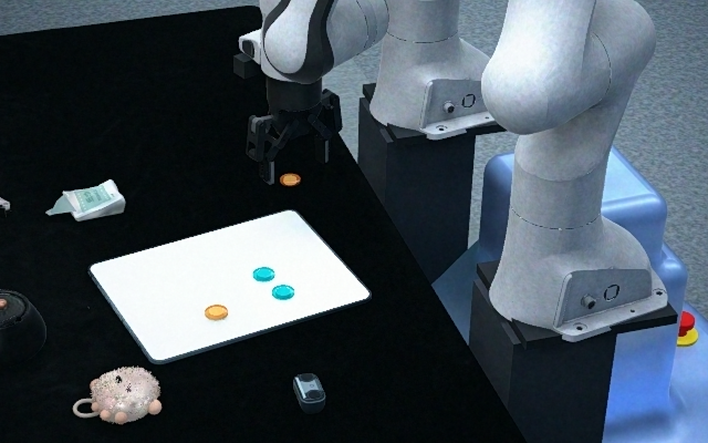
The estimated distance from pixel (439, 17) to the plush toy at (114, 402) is 0.8 m.
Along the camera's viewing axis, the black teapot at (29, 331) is 1.9 m out.
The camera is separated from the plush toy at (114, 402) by 1.8 m.
